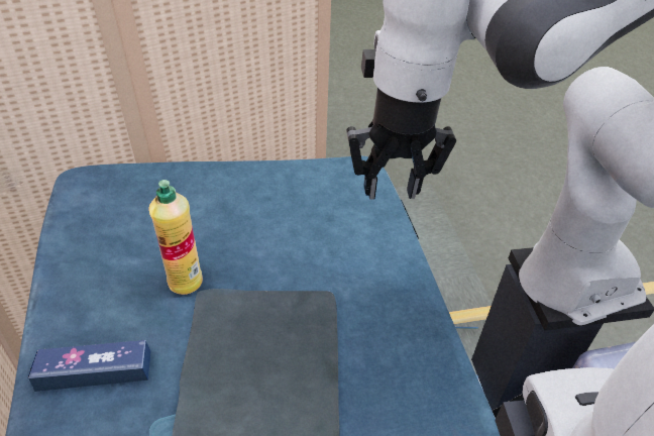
1. gripper aperture needed for the dark blue box? Answer in a sentence.
That'd be about 0.061 metres.
2. To pick up the yellow dish soap bottle at pixel (170, 233), how wide is it across? Tell me briefly.
roughly 0.056 metres
3. How far does the dark blue box lie from the point of view of this shot? Answer in a sentence.
The camera is 0.868 metres from the dark blue box.
4. Measure the straight-line distance from the yellow dish soap bottle at pixel (170, 233) to the dark blue box at pixel (114, 366). Tell me briefly.
Roughly 0.215 metres.
